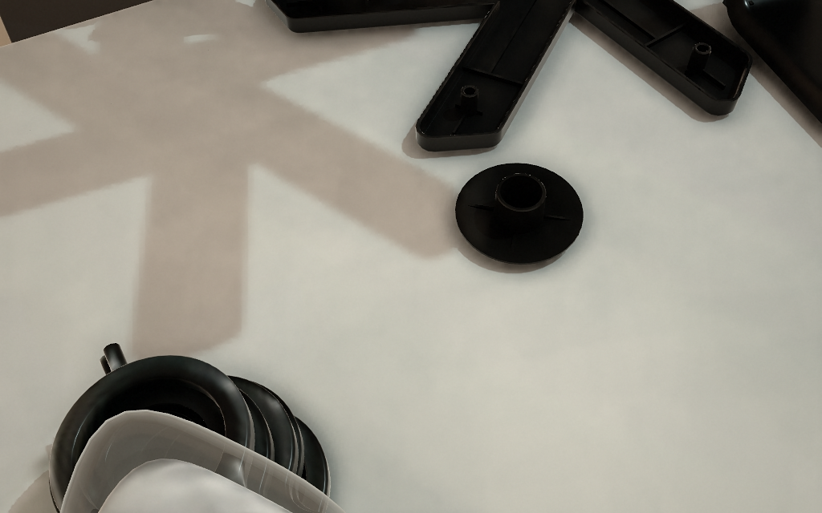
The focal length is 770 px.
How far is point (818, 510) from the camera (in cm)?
24.0
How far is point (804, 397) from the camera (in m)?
0.262
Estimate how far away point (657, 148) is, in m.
0.329
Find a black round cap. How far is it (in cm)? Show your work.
Position in the image: (525, 211)
Opposite edges: (455, 213), (583, 213)
Apparent size = 583 - 455 = 128 px
Actual size ≈ 5.1 cm
Depth = focal length × actual size / apparent size = 770 × 5.1 / 128 = 30.7 cm
